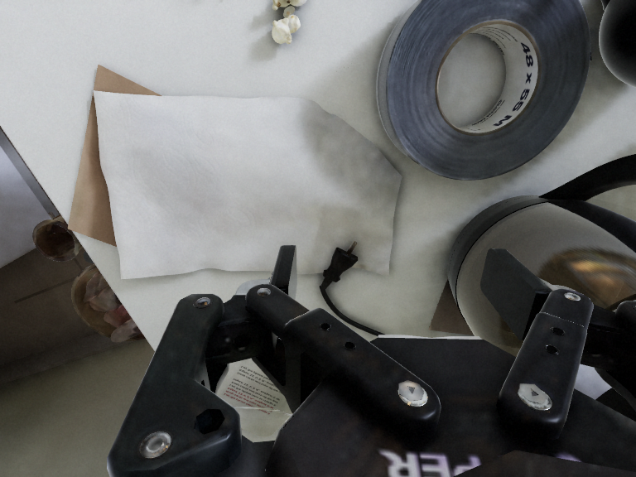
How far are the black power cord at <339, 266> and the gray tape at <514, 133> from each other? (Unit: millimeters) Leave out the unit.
195
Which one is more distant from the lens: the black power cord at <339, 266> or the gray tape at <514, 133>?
black power cord
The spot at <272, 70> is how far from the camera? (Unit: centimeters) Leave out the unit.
30.6
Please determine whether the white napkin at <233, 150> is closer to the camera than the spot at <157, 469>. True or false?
False
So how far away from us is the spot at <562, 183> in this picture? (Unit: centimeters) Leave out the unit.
34.8
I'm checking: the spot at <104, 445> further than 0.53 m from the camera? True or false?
True
